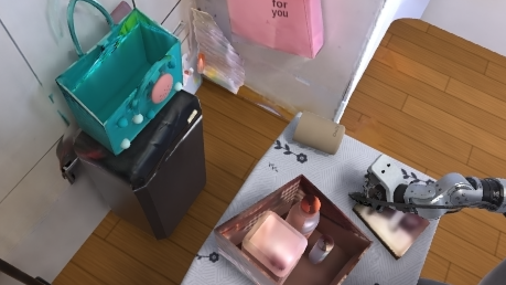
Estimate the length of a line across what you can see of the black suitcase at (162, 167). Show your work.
True span ≈ 35.7 cm
Endpoints: (100, 192), (204, 152)
Apparent span = √((204 − 100)² + (192 − 152)²) = 111 px
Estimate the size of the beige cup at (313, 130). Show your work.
True span ≈ 10.6 cm
Endpoints: (297, 124), (341, 142)
Apparent span = √((341 − 297)² + (142 − 124)²) = 48 px
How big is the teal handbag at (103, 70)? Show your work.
True span ≈ 31.4 cm
Endpoints: (71, 111), (148, 16)
Apparent span = √((148 − 71)² + (111 − 16)²) = 122 px
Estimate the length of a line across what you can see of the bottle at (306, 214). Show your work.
True span ≈ 5.2 cm
Endpoints: (295, 204), (317, 223)
Apparent span = √((317 − 295)² + (223 − 204)²) = 29 px
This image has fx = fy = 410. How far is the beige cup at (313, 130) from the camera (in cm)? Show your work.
Depth = focal length × true span / apparent span = 410 × 10.6 / 48 = 90.5 cm
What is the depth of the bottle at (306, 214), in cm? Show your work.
Depth = focal length × true span / apparent span = 410 × 5.2 / 29 = 73.5 cm
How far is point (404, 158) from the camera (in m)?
1.895
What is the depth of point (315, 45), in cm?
139.3
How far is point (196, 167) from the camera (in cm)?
147.4
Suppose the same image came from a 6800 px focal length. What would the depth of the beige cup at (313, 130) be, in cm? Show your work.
Depth = focal length × true span / apparent span = 6800 × 10.6 / 48 = 1501.7 cm
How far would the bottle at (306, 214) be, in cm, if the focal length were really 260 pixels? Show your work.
Depth = focal length × true span / apparent span = 260 × 5.2 / 29 = 46.6 cm
